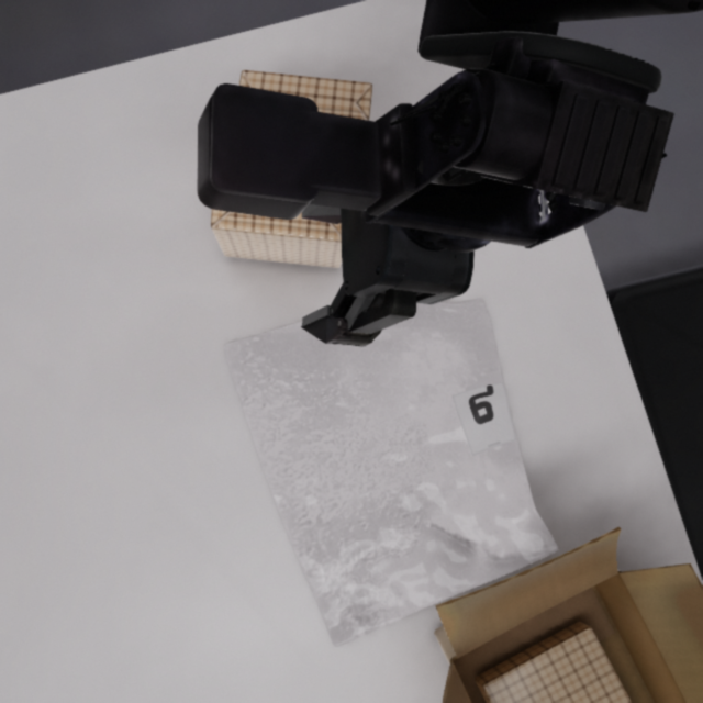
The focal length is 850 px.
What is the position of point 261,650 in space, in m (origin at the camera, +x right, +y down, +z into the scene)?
(-0.073, 0.244, 0.688)

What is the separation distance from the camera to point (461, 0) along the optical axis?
1.284 ft

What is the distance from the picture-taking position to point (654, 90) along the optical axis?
0.350m

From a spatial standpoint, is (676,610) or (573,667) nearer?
(676,610)

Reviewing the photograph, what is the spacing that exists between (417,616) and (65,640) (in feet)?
0.940

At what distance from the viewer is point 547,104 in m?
0.328

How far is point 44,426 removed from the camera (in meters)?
0.704

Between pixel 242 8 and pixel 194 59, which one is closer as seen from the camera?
pixel 194 59

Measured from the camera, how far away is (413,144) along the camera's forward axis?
357 millimetres

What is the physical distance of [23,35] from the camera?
1558 millimetres

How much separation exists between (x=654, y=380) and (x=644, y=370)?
0.069 feet

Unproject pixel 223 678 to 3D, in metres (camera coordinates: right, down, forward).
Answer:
(-0.104, 0.264, 0.684)

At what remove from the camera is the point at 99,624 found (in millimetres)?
686

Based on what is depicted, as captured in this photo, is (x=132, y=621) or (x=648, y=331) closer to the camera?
(x=132, y=621)

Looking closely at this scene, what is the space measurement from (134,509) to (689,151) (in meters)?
1.321

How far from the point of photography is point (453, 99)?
0.333 m

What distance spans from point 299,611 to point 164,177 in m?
0.385

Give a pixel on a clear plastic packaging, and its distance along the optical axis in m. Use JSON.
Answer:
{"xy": [383, 526], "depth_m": 0.699}
